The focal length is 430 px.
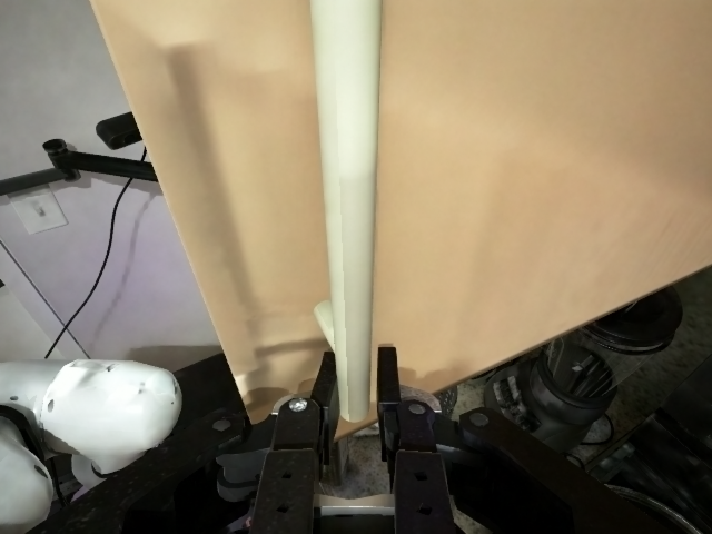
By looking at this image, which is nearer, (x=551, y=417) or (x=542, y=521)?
(x=542, y=521)

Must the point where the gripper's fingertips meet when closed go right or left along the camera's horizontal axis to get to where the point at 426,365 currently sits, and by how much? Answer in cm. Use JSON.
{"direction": "right", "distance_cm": 3.6}

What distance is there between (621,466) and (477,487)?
0.801m

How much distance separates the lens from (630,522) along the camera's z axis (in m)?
0.086

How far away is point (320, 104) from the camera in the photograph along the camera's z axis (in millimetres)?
81

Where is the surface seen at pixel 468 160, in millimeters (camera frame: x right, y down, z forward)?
(38, -35, 144)

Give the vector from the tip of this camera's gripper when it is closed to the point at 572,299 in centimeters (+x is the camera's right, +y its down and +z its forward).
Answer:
(12.8, -2.3, 8.7)

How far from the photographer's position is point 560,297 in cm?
24.7

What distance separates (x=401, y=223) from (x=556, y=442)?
777mm

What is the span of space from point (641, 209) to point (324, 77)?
210 millimetres

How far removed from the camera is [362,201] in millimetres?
93

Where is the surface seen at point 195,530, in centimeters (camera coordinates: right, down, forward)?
(-4.1, 6.8, 11.1)

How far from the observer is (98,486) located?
9.5 centimetres

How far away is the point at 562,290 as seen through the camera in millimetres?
242

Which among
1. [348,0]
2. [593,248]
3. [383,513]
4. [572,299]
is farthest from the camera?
[572,299]

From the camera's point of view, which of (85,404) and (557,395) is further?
(557,395)

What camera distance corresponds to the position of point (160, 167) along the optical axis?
101mm

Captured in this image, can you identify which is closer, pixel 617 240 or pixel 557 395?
pixel 617 240

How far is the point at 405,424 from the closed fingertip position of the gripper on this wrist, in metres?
0.053

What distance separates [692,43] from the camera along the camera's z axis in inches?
6.14

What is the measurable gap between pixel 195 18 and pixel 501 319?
0.651ft

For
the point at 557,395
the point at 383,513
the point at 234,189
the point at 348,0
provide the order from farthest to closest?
the point at 557,395
the point at 234,189
the point at 383,513
the point at 348,0

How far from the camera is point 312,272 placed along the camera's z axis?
0.145m

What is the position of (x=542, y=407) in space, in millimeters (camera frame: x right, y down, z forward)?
(332, 251, 769)

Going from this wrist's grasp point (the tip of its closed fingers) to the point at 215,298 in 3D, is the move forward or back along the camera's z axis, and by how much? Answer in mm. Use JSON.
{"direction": "back", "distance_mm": 35}

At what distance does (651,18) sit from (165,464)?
0.631ft

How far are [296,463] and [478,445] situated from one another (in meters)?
0.048
